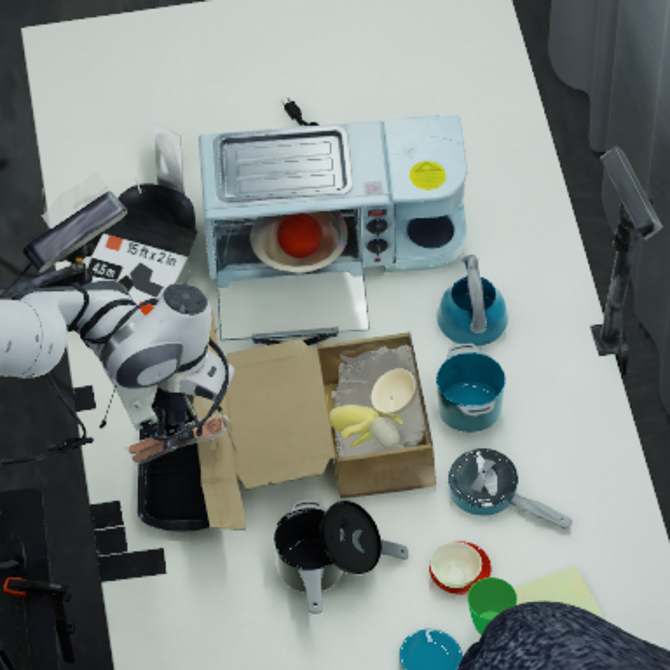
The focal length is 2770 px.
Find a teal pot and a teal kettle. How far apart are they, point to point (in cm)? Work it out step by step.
Teal pot: at (477, 382), depth ≈ 464.9 cm
Teal kettle: at (468, 321), depth ≈ 466.3 cm
Difference across the image ≈ 10.3 cm
Depth difference = 466.3 - 464.9 = 1.4 cm
Straight-line distance = √(difference across the image² + depth difference²) = √(10.3² + 1.4²) = 10.4 cm
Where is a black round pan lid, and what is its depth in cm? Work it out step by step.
Location: (356, 533)
Edge pixels: (324, 514), (378, 563)
Size in pixels = √((378 - 324)² + (563 - 514)²) = 73 px
Actual size ≈ 12.1 cm
Depth = focal length · actual size / size in pixels = 2770 · 12.1 / 73 = 459.1 cm
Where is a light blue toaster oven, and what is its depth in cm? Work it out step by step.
Location: (376, 184)
Edge pixels: (330, 124), (345, 331)
Size in pixels = √((345 - 330)² + (331 - 124)²) = 208 px
Actual size ≈ 35.7 cm
Depth = focal length · actual size / size in pixels = 2770 · 35.7 / 208 = 475.4 cm
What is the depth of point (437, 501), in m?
4.52
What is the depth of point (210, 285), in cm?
480.5
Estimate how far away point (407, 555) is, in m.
4.45
